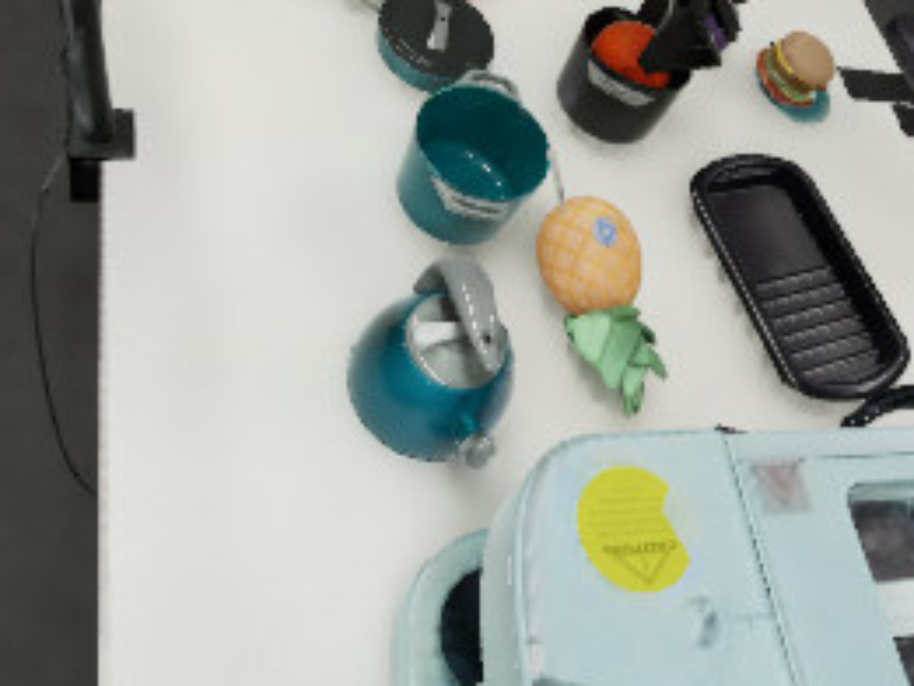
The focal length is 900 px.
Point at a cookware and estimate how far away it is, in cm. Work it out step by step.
Pixel: (453, 22)
Endpoints: (382, 5), (489, 59)
Apparent size = sqrt((489 - 382)**2 + (59 - 5)**2) = 120 px
Real size ~ 11.0 cm
Depth = focal length * real size / apparent size = 900 * 11.0 / 120 = 82.5 cm
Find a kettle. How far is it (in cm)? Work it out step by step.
Pixel: (425, 407)
Endpoints: (406, 455), (468, 255)
Apparent size = sqrt((468 - 406)**2 + (455 - 255)**2) = 209 px
Real size ~ 15.1 cm
Depth = focal length * real size / apparent size = 900 * 15.1 / 209 = 65.0 cm
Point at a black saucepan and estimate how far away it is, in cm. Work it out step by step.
Pixel: (604, 99)
Endpoints: (574, 38), (658, 122)
Apparent size = sqrt((658 - 574)**2 + (122 - 38)**2) = 119 px
Real size ~ 10.9 cm
Depth = focal length * real size / apparent size = 900 * 10.9 / 119 = 82.4 cm
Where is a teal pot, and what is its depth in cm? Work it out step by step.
Pixel: (474, 120)
Endpoints: (418, 227), (520, 95)
Apparent size = sqrt((520 - 418)**2 + (227 - 95)**2) = 167 px
Real size ~ 14.0 cm
Depth = focal length * real size / apparent size = 900 * 14.0 / 167 = 75.4 cm
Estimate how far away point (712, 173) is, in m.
0.863
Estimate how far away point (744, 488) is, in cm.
48.6
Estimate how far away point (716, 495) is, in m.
0.473
